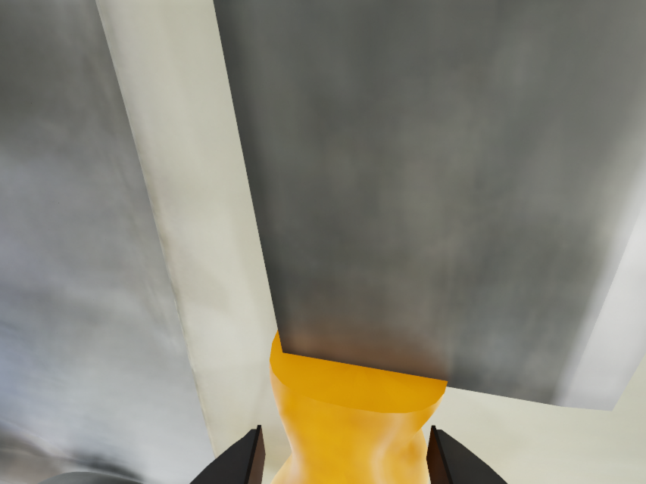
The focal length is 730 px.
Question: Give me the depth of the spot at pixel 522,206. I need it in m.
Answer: approximately 0.067 m

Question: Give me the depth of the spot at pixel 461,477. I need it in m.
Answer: approximately 0.117 m

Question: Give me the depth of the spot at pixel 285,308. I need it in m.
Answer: approximately 0.094 m

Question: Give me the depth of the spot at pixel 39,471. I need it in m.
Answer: approximately 0.526 m

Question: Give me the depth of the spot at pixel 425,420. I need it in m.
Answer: approximately 0.106 m

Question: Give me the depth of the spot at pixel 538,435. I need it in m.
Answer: approximately 0.158 m

